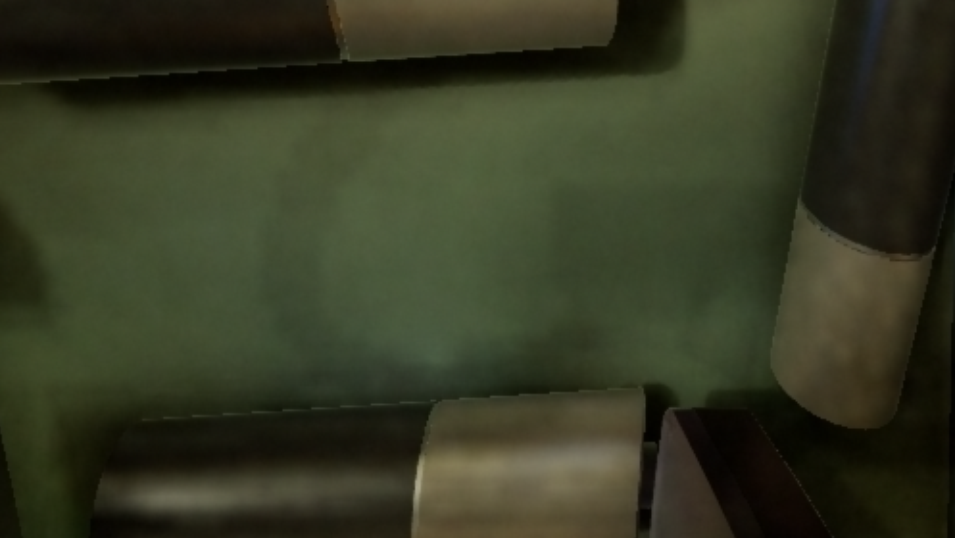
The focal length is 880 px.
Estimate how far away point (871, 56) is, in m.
0.064
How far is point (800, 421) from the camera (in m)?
0.086
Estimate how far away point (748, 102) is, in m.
0.075
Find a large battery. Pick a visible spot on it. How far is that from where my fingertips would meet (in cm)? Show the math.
Where the fingertips would meet: at (342, 474), depth: about 8.1 cm
Large battery: at (173, 535), depth: about 7.4 cm
Forward = object depth - fingertip depth = 7.4 - 8.1 = -0.7 cm
Right of the fingertips: about -1.4 cm
Down from the fingertips: about 0.3 cm
Total distance = sqrt(forward^2 + right^2 + down^2) = sqrt((-0.7)^2 + (-1.4)^2 + 0.3^2) = 1.6 cm
